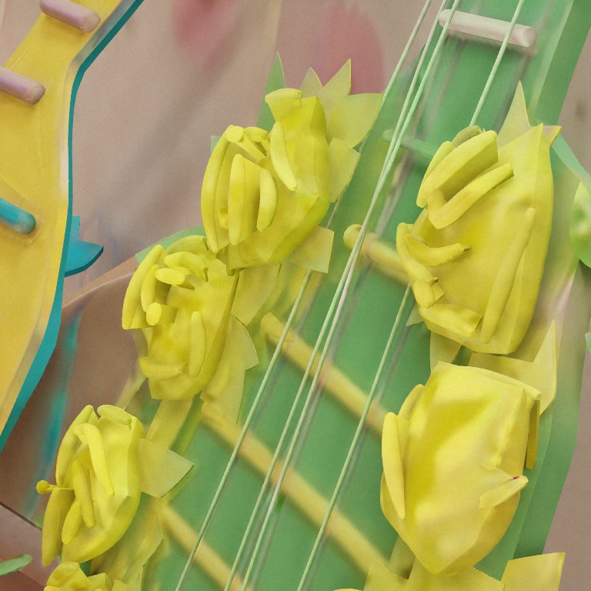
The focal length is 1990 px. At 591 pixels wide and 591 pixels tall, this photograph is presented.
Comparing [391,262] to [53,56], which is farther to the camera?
[53,56]

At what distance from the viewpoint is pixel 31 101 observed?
2.437 feet

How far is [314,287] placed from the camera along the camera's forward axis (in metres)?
0.592

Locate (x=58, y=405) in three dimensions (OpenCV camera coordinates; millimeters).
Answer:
(-82, 38, 690)

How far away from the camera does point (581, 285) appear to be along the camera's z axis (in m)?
0.481

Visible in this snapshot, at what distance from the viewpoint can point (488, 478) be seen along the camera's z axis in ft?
1.474

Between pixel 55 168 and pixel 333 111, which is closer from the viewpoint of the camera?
pixel 333 111

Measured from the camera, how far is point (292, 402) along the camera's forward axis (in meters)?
0.579

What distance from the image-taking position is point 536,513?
46.7cm

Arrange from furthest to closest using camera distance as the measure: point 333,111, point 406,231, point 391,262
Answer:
point 333,111 → point 391,262 → point 406,231

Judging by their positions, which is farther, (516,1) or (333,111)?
(333,111)

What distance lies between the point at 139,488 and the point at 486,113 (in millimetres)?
173

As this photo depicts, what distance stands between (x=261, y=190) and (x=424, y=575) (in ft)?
0.447

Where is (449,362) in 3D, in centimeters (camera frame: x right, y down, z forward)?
(3.9, 1.7, 50.2)

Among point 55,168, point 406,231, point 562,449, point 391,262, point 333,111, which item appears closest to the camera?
point 562,449

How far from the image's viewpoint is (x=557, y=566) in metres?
0.449

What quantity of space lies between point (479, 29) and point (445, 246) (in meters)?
0.082

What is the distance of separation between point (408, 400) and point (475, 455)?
36 millimetres

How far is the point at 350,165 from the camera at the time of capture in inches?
22.51

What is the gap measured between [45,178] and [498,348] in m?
0.276

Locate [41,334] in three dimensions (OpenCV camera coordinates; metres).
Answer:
(-0.086, 0.013, 0.670)

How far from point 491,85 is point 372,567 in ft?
0.450

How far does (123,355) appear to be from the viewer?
67.4 cm
